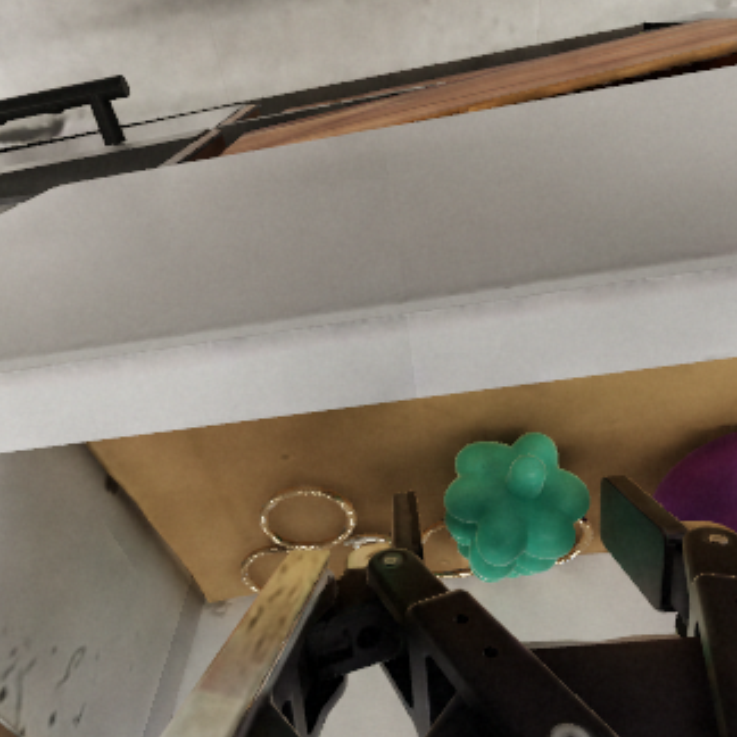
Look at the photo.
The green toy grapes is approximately 1.6 inches in width.
